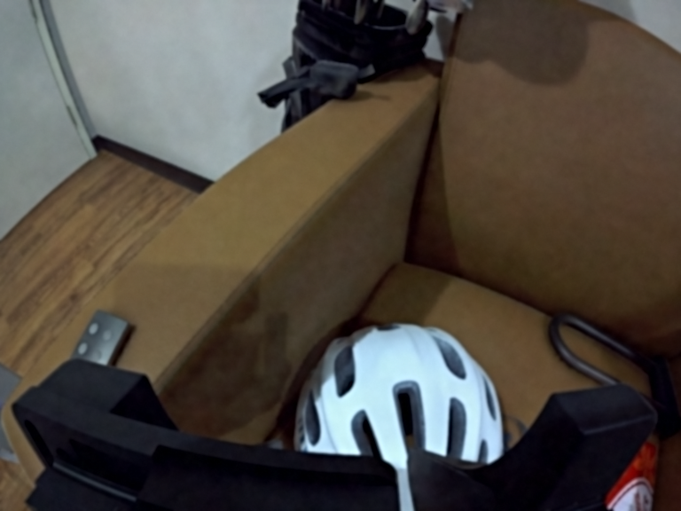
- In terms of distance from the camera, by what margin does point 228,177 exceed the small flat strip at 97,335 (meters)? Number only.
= 0.103
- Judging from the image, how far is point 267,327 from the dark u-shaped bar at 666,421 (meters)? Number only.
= 0.554
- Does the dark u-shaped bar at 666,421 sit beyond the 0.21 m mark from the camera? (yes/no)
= yes
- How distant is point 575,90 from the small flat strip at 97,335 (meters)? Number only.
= 0.508
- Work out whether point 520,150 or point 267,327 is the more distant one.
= point 520,150
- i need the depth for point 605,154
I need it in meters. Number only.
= 0.320
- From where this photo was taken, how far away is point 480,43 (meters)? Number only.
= 0.348
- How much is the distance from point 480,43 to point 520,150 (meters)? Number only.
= 0.142
